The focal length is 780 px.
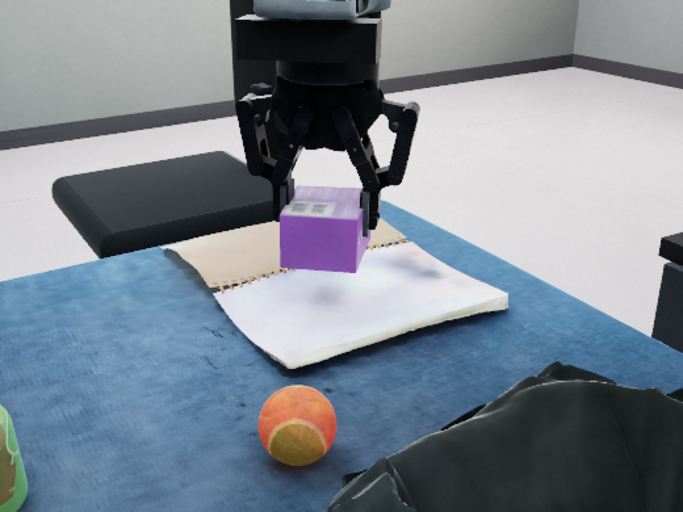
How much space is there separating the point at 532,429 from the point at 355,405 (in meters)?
0.17

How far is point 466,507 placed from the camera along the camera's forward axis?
0.33 meters

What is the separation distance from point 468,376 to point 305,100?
0.23 m

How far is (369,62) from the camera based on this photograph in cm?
48.0

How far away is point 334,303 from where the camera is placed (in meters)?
0.63

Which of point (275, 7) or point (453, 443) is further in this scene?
point (275, 7)

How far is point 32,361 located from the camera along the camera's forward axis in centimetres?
57.3

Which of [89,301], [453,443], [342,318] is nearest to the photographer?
[453,443]

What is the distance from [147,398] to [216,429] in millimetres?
62

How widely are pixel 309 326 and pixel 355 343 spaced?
0.05 meters

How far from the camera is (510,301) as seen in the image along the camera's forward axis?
0.67m

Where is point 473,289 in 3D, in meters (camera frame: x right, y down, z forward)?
(0.109, 0.028, 0.654)

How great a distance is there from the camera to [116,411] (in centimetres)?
51.9

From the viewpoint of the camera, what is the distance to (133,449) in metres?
0.48

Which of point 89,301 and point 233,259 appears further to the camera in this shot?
point 233,259

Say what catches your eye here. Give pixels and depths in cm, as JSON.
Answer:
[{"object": "green patterned container", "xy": [3, 481], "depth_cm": 41.7}, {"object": "spiral notebook", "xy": [426, 292], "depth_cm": 64.6}, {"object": "purple box", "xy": [305, 242], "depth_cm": 58.8}]

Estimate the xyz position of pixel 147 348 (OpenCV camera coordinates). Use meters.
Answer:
(-0.149, 0.071, 0.592)

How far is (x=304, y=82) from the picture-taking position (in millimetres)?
536
